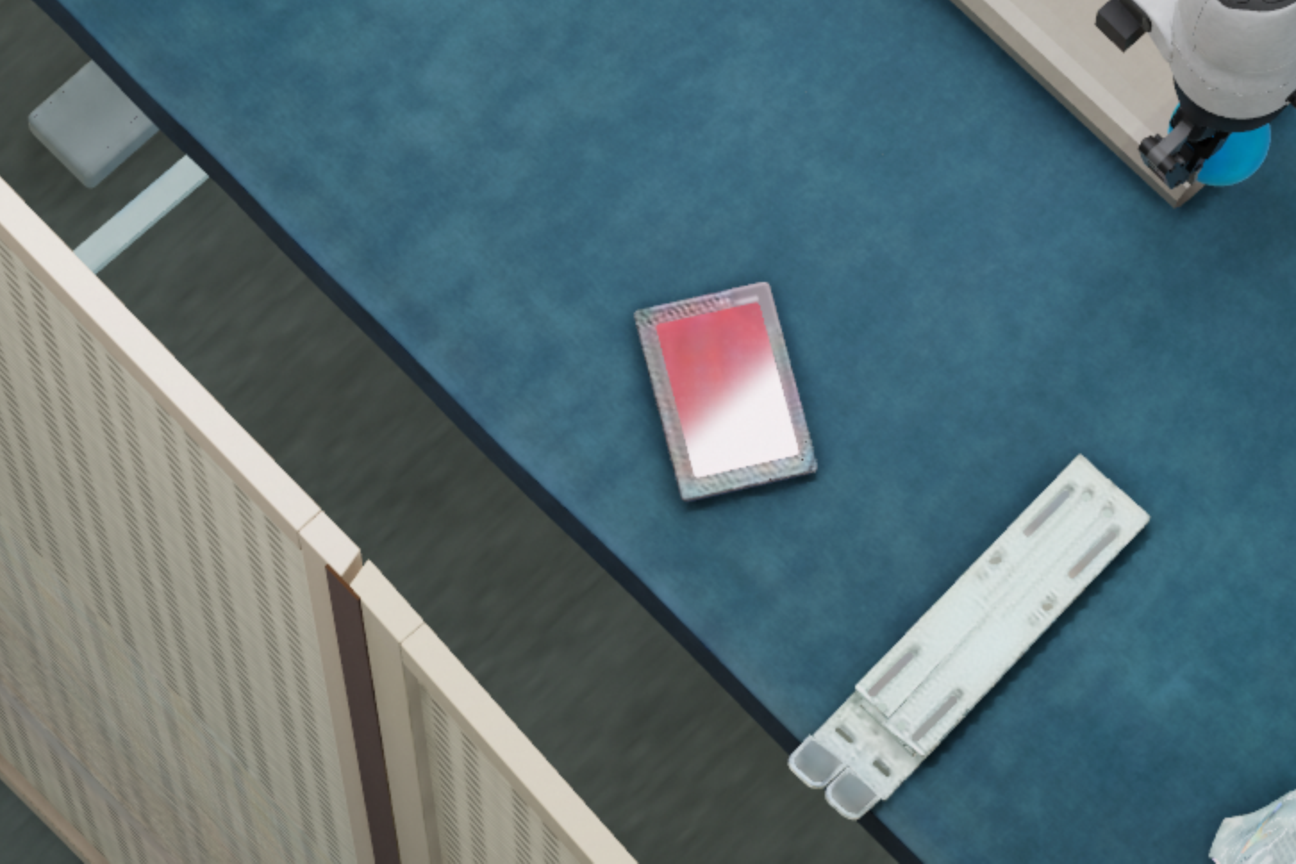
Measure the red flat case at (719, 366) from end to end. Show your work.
True size ≈ 13.1 cm
Opposite edges: (701, 296), (750, 487)
Size in pixels = √((750 - 701)² + (487 - 296)²) = 197 px
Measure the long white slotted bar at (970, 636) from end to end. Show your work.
True size ≈ 27.1 cm
Opposite edges: (824, 792), (1115, 483)
Size in pixels = √((1115 - 824)² + (792 - 483)²) = 424 px
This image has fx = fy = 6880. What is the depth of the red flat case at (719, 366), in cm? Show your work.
Depth = focal length × true size / size in pixels = 6880 × 13.1 / 197 = 457.5 cm
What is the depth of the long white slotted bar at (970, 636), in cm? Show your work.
Depth = focal length × true size / size in pixels = 6880 × 27.1 / 424 = 439.7 cm
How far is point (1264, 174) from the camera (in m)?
4.421
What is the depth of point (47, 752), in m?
4.751
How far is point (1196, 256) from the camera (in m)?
4.402
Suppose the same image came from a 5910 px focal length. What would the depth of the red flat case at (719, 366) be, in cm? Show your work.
Depth = focal length × true size / size in pixels = 5910 × 13.1 / 197 = 393.0 cm
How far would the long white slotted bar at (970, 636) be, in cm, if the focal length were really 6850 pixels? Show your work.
Depth = focal length × true size / size in pixels = 6850 × 27.1 / 424 = 437.8 cm
